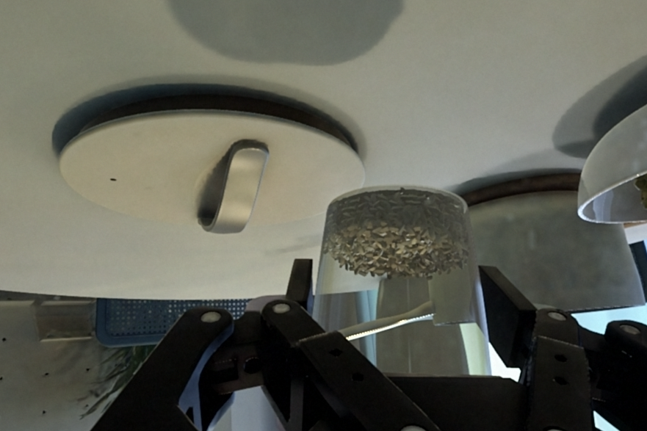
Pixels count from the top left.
fingertip-to-cream disc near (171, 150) displacement: Left 4.5 inches, up 1.6 inches and forward 3.5 inches
